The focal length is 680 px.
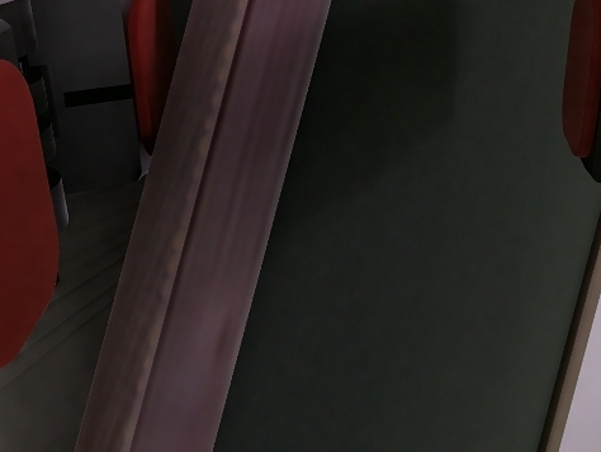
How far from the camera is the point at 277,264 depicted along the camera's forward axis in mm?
162

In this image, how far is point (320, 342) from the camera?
0.183m

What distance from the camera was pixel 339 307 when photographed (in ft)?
0.610

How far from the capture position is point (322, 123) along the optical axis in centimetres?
16.1

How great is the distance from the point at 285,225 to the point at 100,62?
0.055 metres

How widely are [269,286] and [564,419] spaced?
0.273m

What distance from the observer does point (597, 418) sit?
442 millimetres

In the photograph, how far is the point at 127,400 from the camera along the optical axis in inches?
5.37

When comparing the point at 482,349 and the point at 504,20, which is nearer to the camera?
the point at 504,20

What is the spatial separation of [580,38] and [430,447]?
0.554ft

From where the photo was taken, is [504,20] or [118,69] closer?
[118,69]

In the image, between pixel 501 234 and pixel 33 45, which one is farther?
pixel 501 234

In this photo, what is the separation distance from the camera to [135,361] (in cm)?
13.6

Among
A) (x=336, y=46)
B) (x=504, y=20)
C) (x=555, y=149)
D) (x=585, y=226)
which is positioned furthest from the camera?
(x=585, y=226)

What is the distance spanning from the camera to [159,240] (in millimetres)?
135

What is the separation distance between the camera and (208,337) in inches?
5.68

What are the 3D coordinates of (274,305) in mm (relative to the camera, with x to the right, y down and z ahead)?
(-6, 19, 165)

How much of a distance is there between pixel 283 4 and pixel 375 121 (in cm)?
5.1

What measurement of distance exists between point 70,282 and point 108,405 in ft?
0.194

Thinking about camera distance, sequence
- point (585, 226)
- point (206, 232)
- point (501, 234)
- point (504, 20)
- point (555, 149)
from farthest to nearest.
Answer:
point (585, 226) → point (555, 149) → point (501, 234) → point (504, 20) → point (206, 232)

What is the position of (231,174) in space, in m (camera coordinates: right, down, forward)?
(-0.014, -0.010, 0.137)

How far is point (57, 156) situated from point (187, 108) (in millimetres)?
26

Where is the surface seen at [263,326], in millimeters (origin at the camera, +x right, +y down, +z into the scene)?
(-9, 24, 164)
